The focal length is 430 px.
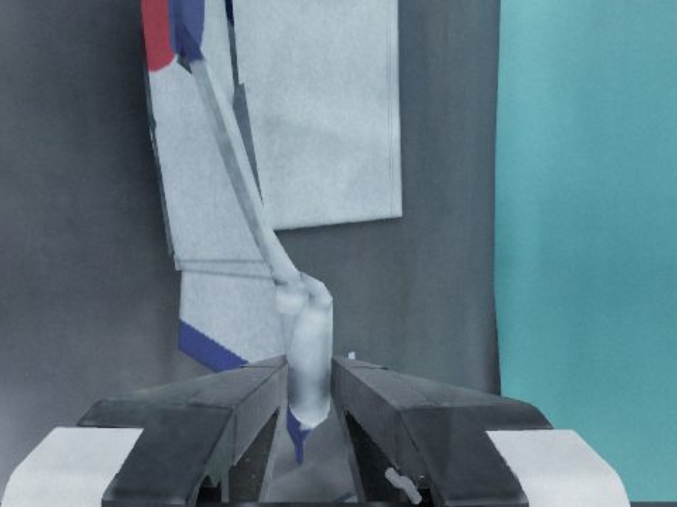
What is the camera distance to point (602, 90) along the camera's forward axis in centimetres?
53.2

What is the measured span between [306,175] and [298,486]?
0.278m

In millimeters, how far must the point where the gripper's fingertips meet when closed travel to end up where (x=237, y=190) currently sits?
64

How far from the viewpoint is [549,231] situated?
22.74 inches

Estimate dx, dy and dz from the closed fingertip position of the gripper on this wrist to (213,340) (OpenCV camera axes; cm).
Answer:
(-5.5, 0.7, 7.0)

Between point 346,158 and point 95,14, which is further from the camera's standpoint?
point 346,158

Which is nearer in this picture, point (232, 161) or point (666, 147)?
point (232, 161)

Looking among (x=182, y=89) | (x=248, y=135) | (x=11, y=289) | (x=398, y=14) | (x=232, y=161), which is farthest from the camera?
(x=398, y=14)

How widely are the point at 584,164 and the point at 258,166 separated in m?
0.427

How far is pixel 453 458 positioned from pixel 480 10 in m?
0.607

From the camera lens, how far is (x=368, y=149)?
413 millimetres

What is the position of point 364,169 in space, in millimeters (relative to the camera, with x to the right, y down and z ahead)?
(24, -80, 411)

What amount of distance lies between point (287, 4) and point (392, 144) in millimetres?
164

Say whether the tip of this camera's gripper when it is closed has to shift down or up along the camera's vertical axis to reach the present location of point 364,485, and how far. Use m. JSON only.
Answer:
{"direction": "down", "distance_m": 0.018}

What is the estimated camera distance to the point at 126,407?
0.070m

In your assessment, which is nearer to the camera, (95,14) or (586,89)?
(95,14)

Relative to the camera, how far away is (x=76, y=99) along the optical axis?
0.241 m

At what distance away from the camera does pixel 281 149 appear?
0.341m

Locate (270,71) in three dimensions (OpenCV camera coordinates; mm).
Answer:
(-54, -142, 329)

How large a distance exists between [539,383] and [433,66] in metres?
0.431

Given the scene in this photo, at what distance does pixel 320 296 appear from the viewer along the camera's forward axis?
14.2 centimetres

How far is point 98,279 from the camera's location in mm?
256

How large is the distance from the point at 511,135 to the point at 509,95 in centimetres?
5.3

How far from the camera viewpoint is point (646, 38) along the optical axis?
501mm

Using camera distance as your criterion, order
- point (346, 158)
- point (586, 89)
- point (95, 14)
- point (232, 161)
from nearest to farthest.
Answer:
point (232, 161), point (95, 14), point (346, 158), point (586, 89)

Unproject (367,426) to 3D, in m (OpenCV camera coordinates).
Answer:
(0.006, 0.038, 0.096)

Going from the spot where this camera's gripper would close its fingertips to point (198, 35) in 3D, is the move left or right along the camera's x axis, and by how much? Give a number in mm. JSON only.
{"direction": "left", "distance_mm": 34}
